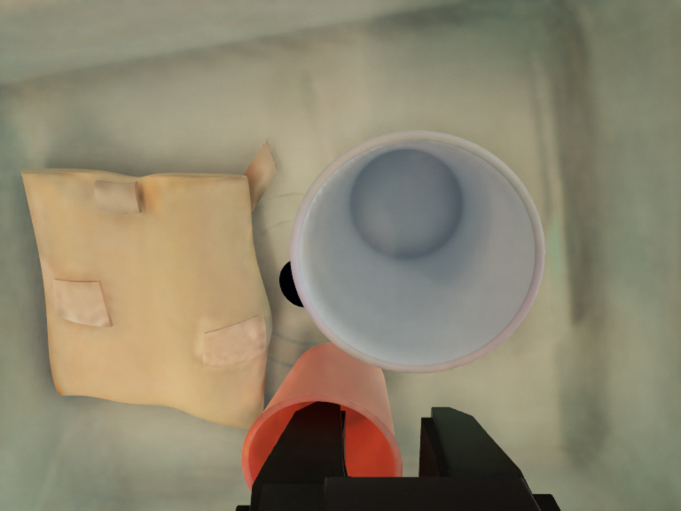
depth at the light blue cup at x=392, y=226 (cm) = 17.4
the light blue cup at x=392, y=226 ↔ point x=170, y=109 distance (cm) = 7.9
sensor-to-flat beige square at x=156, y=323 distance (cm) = 17.5
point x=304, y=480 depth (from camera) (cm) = 11.8
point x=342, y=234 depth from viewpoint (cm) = 15.8
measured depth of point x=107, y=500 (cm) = 20.7
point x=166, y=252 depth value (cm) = 16.7
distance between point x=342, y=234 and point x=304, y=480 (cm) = 6.8
